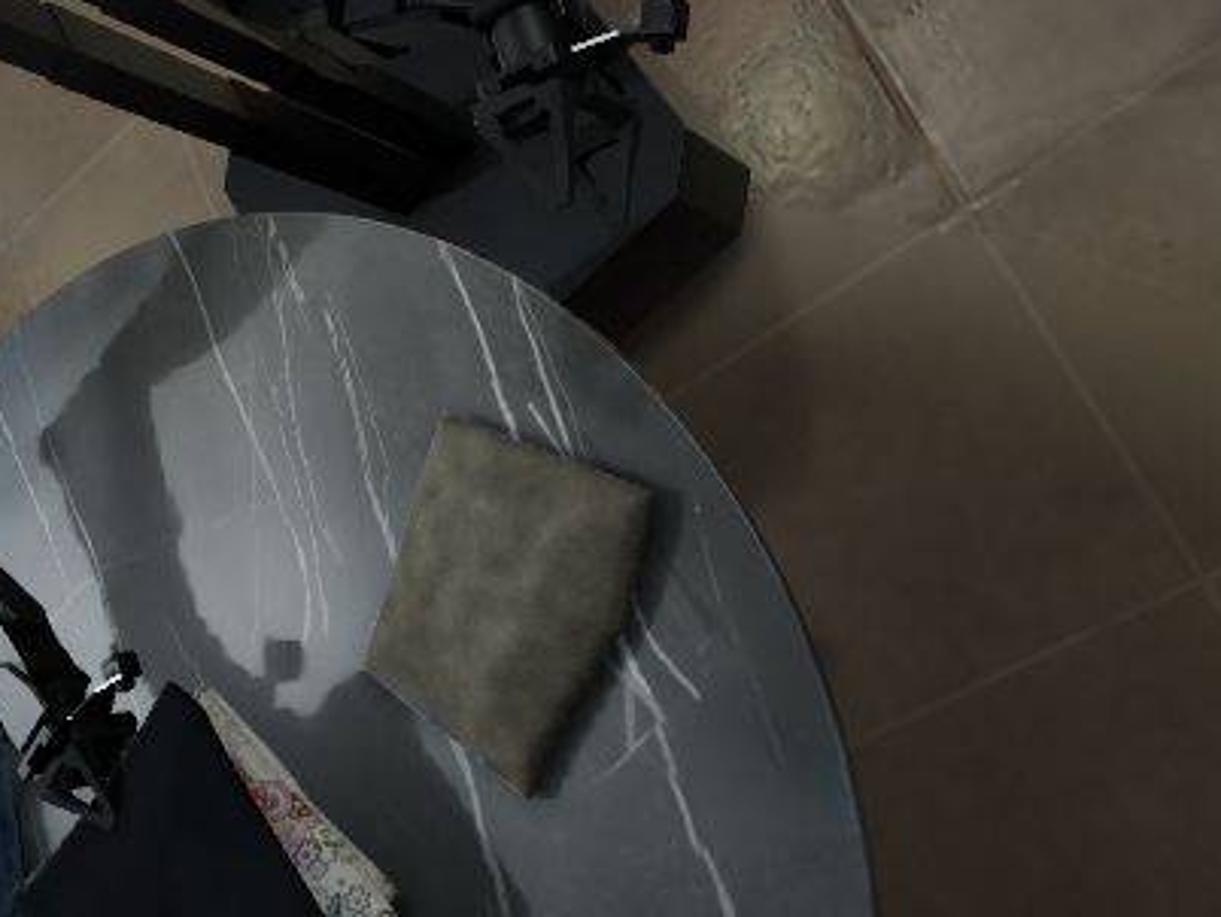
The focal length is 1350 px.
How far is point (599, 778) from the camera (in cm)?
106.6
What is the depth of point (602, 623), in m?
1.048
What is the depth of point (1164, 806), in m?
1.527
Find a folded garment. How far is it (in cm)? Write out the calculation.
Position in the image: (499, 648)
Endpoints: (451, 737), (557, 455)
Apparent size = √((557 - 451)² + (737 - 455)²) = 301 px
True size ≈ 24.9 cm
Depth = focal length · true size / apparent size = 1350 · 24.9 / 301 = 111.7 cm
